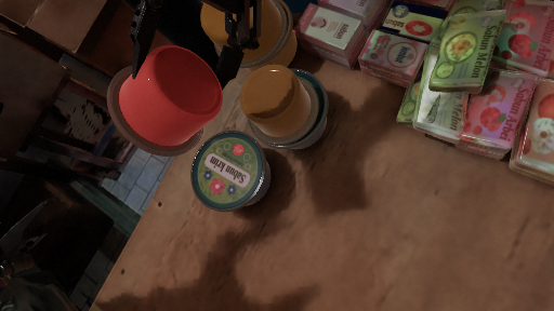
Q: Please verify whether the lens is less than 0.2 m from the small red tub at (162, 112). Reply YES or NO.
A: NO
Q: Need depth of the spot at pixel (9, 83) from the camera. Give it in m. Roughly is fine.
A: 1.15 m
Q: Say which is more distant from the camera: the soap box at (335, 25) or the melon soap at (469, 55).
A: the soap box
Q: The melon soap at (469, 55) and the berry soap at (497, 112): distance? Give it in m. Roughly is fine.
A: 0.07 m
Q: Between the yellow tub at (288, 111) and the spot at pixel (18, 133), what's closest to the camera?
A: the yellow tub at (288, 111)
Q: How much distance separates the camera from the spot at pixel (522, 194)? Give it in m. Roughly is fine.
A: 0.42 m
